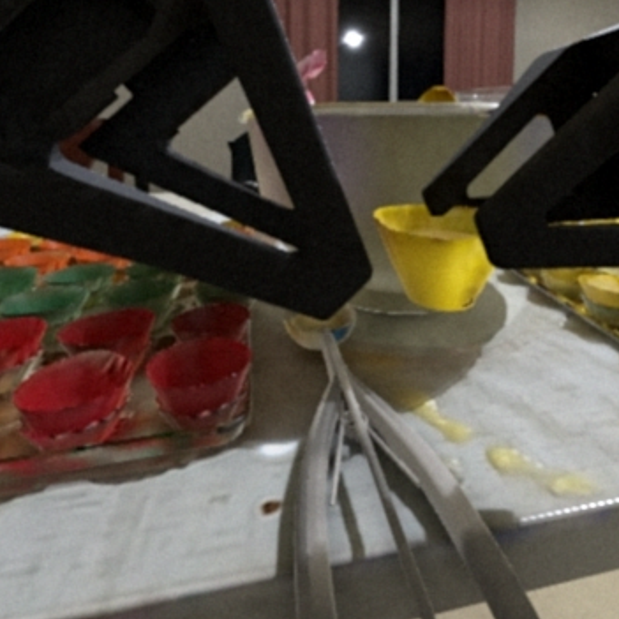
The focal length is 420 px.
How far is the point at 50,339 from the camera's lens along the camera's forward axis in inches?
11.78

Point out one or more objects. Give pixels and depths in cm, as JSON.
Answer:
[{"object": "filled baking cup", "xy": [448, 246], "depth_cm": 9.5}]

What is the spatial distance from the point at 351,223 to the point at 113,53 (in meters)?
0.049

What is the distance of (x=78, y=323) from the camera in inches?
10.39

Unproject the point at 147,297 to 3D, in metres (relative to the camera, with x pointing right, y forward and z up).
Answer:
(-0.109, 0.323, 0.021)

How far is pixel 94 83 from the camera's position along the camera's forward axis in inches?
2.50

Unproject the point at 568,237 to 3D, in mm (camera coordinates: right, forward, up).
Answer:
(60, 89, 17)

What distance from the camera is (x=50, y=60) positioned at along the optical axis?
0.059 meters

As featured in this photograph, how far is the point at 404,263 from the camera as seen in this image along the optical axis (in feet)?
0.353

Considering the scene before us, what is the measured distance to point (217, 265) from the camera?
0.080 meters

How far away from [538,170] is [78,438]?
0.641 ft

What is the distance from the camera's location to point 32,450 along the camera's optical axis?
215mm

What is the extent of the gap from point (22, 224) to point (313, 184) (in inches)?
1.74

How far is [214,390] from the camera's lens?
7.93 inches
